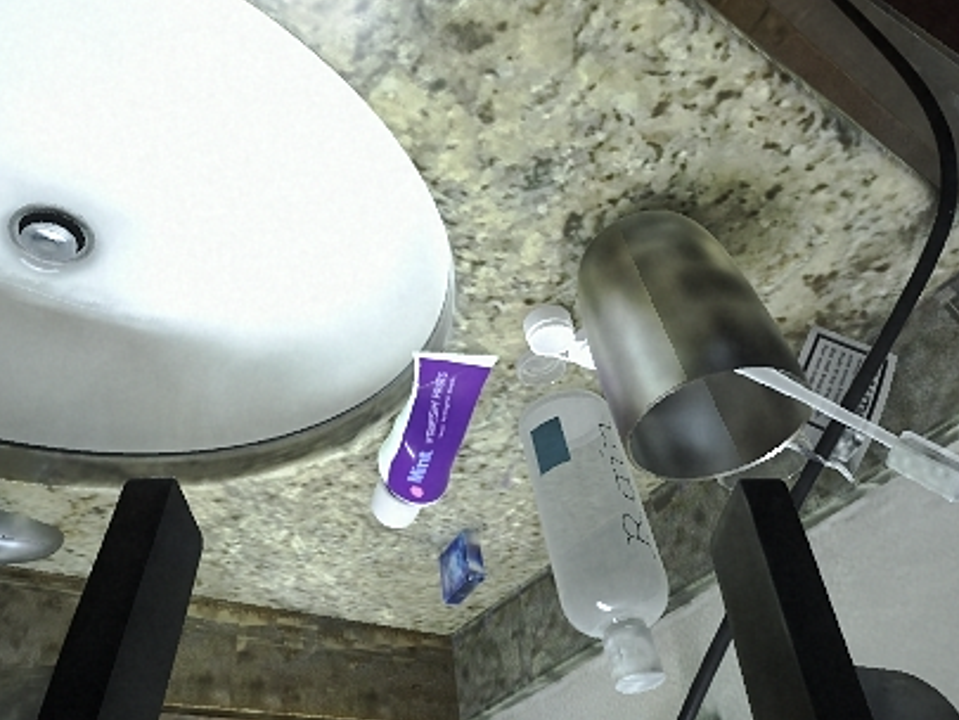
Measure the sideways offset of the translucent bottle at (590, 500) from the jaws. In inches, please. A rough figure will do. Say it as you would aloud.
three inches to the right
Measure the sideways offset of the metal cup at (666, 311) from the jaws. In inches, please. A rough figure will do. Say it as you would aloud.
three inches to the right
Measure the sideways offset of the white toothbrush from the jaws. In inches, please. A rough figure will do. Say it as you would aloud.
six inches to the right
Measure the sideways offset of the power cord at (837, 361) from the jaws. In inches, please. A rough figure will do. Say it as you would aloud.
nine inches to the right
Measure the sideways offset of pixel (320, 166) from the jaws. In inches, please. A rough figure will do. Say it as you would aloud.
four inches to the left
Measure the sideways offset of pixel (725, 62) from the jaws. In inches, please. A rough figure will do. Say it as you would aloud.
five inches to the right
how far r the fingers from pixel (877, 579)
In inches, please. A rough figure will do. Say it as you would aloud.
sixteen inches
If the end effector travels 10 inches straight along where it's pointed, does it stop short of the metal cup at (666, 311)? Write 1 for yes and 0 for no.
0
